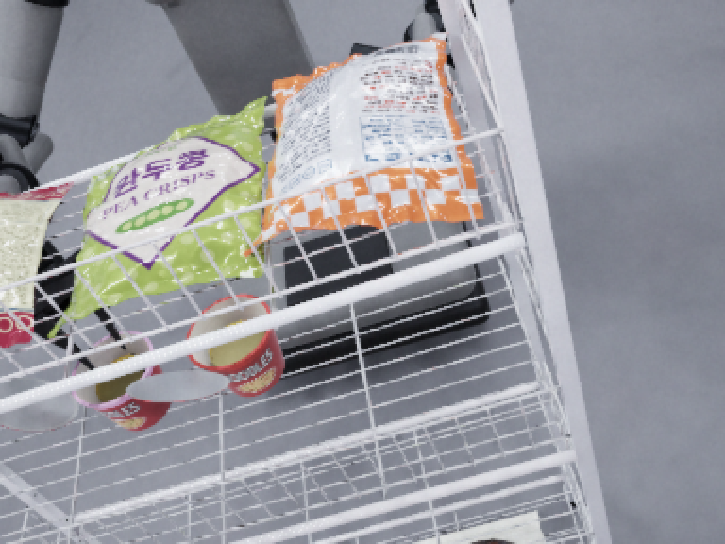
**Question:** checking depth order, pixel [673, 148] or the red container at pixel [265, 376] nearer the camera?
**Answer:** the red container at pixel [265, 376]

**Question:** closer to camera: pixel [312, 325] or the white wire rack at pixel [529, 195]?
**Answer:** the white wire rack at pixel [529, 195]

**Question:** Out of pixel [80, 301] and pixel [503, 89], which one is the farther away?
**Answer:** pixel [80, 301]

**Question:** Distance from the red container at pixel [265, 376] to the white wire rack at pixel [529, 195]?
**Answer:** 0.43 m

**Question:** Estimate how far from the lens pixel [395, 384] is.
**Answer:** 1.56 m

